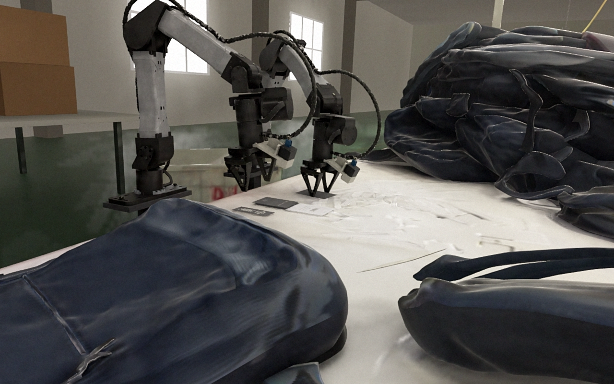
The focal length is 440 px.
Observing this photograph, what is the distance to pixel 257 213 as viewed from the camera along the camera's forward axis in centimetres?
102.7

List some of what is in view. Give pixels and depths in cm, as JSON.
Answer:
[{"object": "navy bag", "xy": [473, 313], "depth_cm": 39.1}, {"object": "navy backpack", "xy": [584, 206], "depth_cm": 100.0}]

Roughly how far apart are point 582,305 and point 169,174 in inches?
39.70

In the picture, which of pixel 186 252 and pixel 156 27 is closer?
pixel 186 252

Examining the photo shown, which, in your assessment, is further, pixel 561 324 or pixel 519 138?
pixel 519 138

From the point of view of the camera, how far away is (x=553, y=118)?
1341mm

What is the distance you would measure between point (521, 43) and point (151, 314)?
1492 mm

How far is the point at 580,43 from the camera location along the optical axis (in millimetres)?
1509

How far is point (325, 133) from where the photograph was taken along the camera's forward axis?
1170 millimetres

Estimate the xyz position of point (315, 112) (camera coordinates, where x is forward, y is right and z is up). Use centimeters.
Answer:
(115.4, 2.3, 21.0)

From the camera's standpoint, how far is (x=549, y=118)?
134.7cm

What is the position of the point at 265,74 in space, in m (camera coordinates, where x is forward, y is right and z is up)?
(1.322, -0.123, 0.352)

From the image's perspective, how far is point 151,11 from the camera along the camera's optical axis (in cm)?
94.5

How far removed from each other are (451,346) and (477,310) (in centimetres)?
7.2

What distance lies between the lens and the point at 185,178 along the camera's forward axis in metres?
2.270

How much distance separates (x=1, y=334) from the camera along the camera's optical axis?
42.7 centimetres

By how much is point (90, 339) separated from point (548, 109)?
1.406 meters

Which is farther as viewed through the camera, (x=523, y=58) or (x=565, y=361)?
(x=523, y=58)
